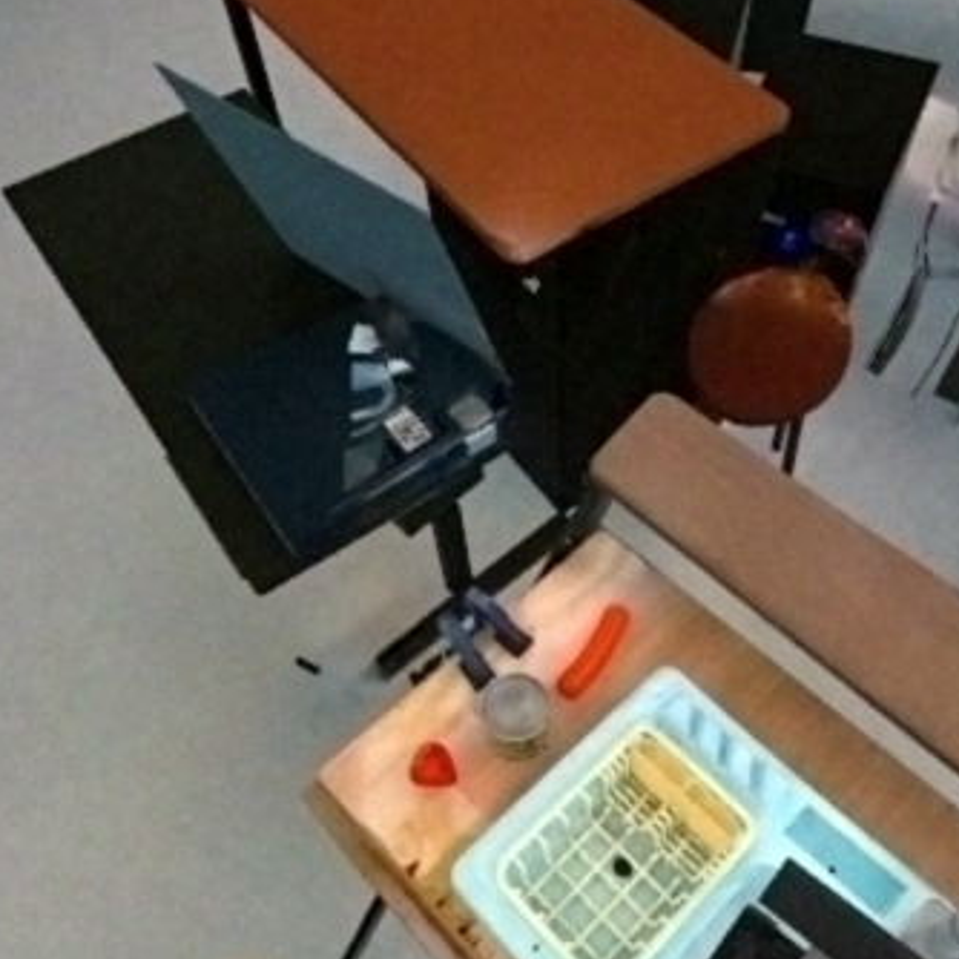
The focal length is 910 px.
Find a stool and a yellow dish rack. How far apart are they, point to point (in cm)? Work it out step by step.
Stool: at (765, 357), depth ~ 146.6 cm
Yellow dish rack: at (673, 788), depth ~ 72.7 cm
Difference across the image ~ 57.4 cm
Depth difference = 146.6 - 72.7 = 73.9 cm
Straight-line distance = sqrt(difference across the image**2 + depth difference**2) = sqrt(57.4**2 + 73.9**2) = 93.6 cm
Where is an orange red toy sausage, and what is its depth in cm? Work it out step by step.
Position in the image: (613, 633)
Edge pixels: (564, 697), (625, 608)
Apparent size = sqrt((625 - 564)**2 + (697 - 608)**2) = 108 px
Actual size ~ 10.7 cm
Distance from the camera = focal length * actual size / apparent size = 910 * 10.7 / 108 = 90.2 cm
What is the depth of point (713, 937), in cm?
72.8
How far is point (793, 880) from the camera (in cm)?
49.5
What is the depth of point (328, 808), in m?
0.830
